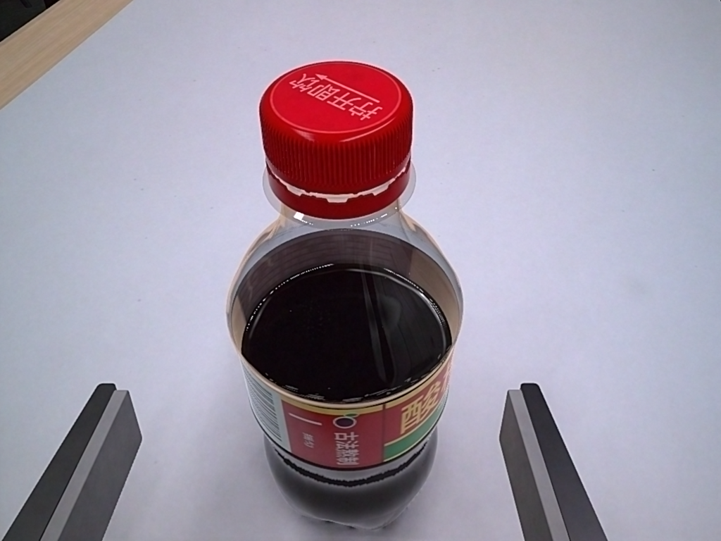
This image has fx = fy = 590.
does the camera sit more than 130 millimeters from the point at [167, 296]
Yes
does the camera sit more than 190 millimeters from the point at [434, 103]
Yes
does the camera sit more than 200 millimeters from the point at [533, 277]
Yes
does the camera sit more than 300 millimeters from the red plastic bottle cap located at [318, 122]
No
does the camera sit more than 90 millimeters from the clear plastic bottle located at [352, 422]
Yes
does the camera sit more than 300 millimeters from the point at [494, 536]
No
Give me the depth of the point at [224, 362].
263 millimeters
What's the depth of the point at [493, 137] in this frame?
376 millimeters
